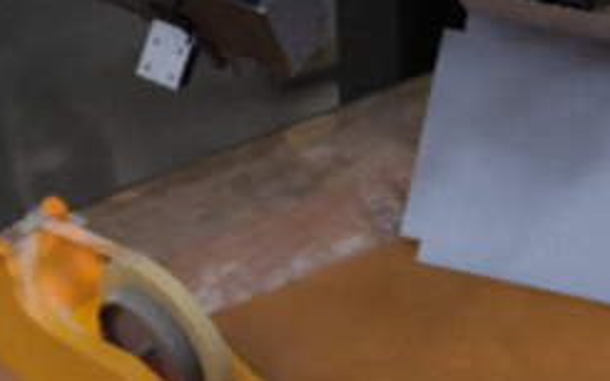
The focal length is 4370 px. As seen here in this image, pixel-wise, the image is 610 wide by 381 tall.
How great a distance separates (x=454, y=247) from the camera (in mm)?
2663

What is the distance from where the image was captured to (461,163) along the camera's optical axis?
8.738ft

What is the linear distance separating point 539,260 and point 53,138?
141.9 centimetres

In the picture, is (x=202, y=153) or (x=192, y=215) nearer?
(x=192, y=215)

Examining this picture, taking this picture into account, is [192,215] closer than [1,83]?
Yes

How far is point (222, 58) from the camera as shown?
101.26 inches

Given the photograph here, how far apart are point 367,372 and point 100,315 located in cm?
17.2

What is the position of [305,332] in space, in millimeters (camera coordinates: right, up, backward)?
(0, -86, -2636)

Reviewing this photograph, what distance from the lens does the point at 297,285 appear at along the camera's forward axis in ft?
8.725

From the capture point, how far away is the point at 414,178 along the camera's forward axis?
267.0 centimetres

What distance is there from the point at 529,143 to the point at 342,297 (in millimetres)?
147

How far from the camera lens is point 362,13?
10.727ft

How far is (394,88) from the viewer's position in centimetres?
275.9

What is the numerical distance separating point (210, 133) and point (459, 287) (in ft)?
4.517

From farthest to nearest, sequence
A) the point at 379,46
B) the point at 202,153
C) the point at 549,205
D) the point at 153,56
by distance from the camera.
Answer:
the point at 202,153
the point at 379,46
the point at 549,205
the point at 153,56

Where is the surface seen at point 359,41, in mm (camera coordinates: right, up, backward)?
(41, 113, -3303)

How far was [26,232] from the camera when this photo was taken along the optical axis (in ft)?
8.478
